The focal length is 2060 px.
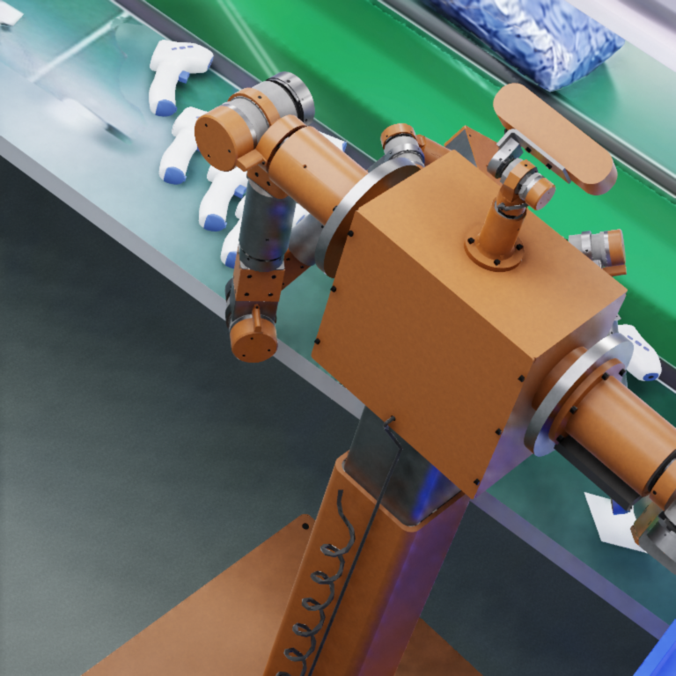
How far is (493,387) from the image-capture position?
226.9 centimetres

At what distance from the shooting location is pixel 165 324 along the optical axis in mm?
3873

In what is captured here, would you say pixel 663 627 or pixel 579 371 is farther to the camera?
pixel 663 627

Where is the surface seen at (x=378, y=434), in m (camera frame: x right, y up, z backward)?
(0.050, -0.117, -2.503)

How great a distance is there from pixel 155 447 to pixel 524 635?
0.73m

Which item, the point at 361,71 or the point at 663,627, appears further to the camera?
the point at 361,71

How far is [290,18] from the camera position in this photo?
334.1 cm

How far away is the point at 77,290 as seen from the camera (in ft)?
12.74

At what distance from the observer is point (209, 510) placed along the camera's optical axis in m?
3.62

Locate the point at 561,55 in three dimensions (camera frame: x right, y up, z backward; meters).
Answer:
(0.357, 0.453, -3.292)

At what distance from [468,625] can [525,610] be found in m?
0.11

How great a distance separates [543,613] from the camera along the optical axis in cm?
362.3

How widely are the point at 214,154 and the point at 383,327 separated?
0.31 m

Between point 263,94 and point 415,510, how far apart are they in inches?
21.30

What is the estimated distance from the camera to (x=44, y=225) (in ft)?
13.03

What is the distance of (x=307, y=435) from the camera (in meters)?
3.77

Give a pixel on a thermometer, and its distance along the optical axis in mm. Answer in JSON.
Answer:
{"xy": [176, 159], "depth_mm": 3010}

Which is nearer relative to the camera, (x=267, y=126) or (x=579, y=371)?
(x=579, y=371)
